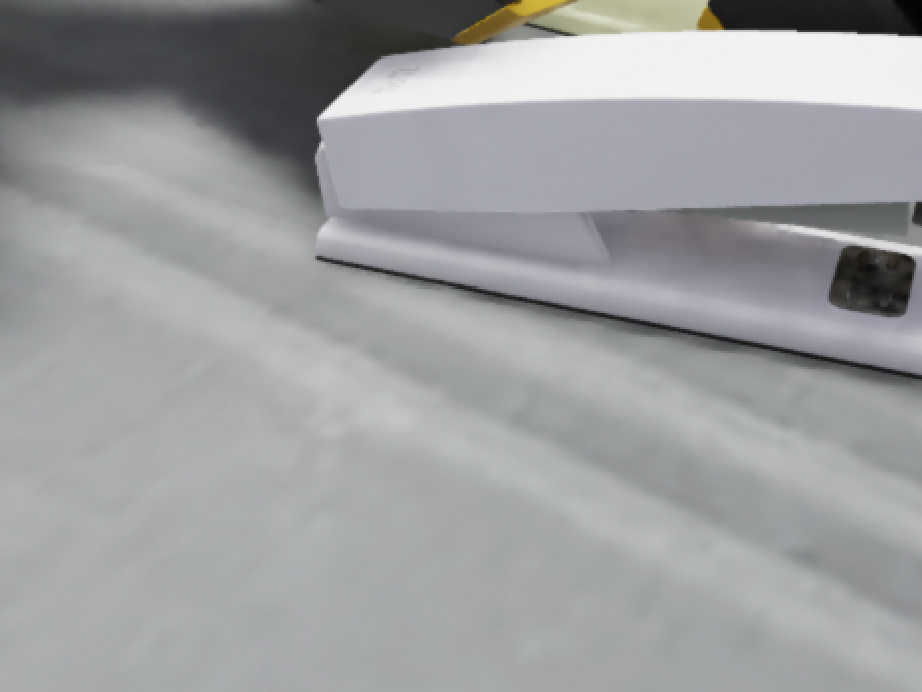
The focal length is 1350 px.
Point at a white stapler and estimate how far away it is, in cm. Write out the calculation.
Location: (495, 202)
Edges: (319, 178), (913, 209)
Apparent size = √((913 − 319)² + (209 − 178)²) = 595 px
Physical size ≈ 10.7 cm
Distance from the camera = focal length × physical size / apparent size = 1350 × 10.7 / 595 = 24.3 cm
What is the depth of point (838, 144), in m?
0.22
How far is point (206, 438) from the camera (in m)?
0.21
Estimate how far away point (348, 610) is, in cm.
18.6
